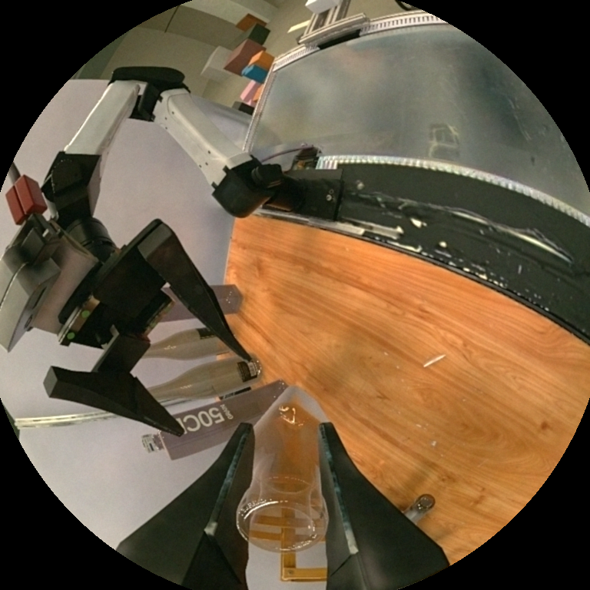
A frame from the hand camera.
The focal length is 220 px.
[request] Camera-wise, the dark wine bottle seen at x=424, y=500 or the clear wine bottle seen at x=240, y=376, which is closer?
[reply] The dark wine bottle
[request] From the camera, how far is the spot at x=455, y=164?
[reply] About 7.2 inches
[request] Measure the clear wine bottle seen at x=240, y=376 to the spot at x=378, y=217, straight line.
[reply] About 16.3 inches
